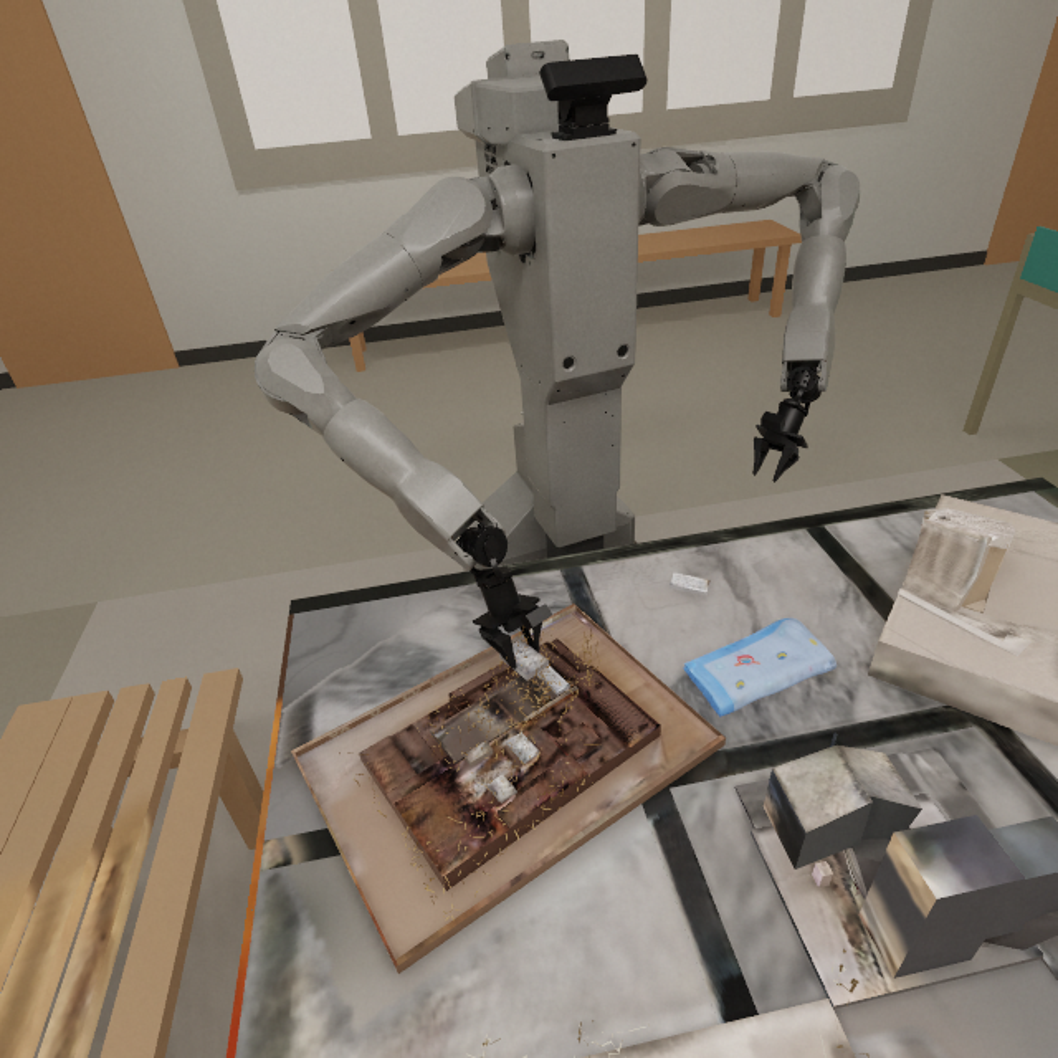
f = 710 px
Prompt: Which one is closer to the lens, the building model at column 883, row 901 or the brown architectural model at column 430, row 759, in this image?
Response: the building model

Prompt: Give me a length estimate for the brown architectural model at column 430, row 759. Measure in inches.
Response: 17.1 in

